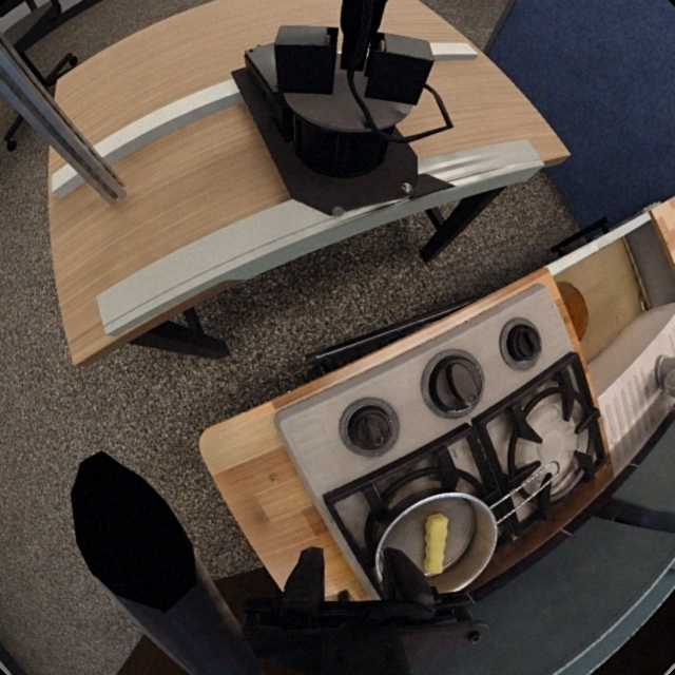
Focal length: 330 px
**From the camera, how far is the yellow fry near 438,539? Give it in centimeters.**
21.0 cm.

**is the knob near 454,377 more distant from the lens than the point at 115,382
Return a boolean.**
False

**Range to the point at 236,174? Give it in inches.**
11.2 in.

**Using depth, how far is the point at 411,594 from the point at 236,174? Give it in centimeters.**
34.7 cm.

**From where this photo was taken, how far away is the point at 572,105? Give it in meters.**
0.632 m.

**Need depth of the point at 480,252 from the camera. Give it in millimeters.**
859 mm.

